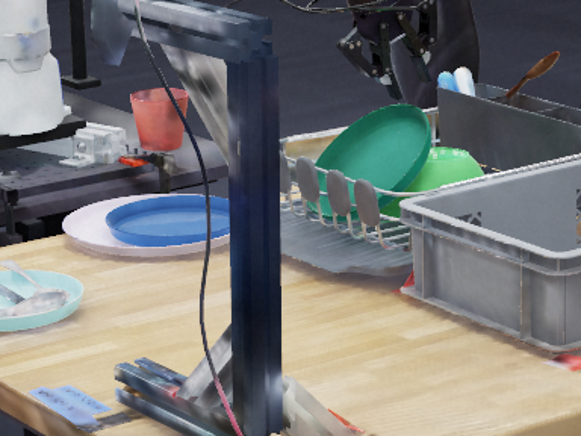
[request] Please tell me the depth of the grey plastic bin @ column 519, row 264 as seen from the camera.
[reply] Roughly 2.61 m.
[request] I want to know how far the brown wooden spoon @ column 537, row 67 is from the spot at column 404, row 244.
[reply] Roughly 0.38 m.
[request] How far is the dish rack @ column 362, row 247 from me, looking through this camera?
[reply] About 2.94 m from the camera.
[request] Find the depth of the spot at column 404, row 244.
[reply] Its depth is about 2.84 m.
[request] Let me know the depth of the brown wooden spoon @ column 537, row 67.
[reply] Roughly 3.09 m from the viewpoint.
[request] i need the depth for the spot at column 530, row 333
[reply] I'd estimate 2.64 m.
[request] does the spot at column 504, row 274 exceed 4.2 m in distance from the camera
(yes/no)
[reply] No
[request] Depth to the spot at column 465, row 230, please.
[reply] It's about 2.70 m away.
